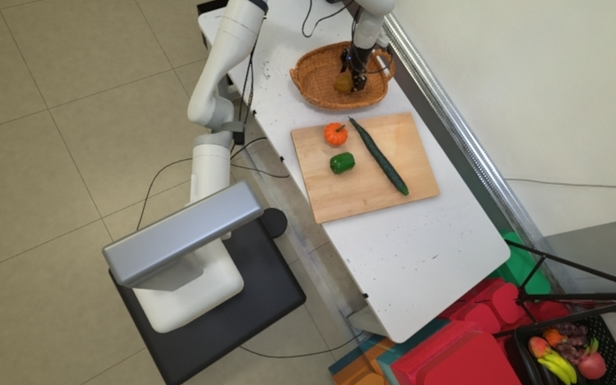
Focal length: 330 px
Operator: Out of the dark green cucumber at (372, 146) and point (40, 4), which one is the farther away?
A: point (40, 4)
B: the dark green cucumber at (372, 146)
Robot: A: point (40, 4)
Operator: Out of point (204, 182) and the toy fruit at (591, 357), which one is the farther away?
A: point (204, 182)
B: the toy fruit at (591, 357)
Robot: B: the toy fruit at (591, 357)
Operator: Out of point (214, 202) and point (147, 124), which one is the farther away?
A: point (147, 124)
B: point (214, 202)
Robot: A: point (147, 124)
Operator: Out of point (18, 145) and point (129, 299), which one is the farther away?
A: point (18, 145)
B: point (129, 299)
Robot: A: point (18, 145)
Operator: How far from the dark green cucumber at (372, 146) is the toy fruit at (591, 357)?
A: 1.7 ft
B: 0.8 ft
C: 7.0 ft
D: 3.5 ft
Robot: D: 3.5 ft
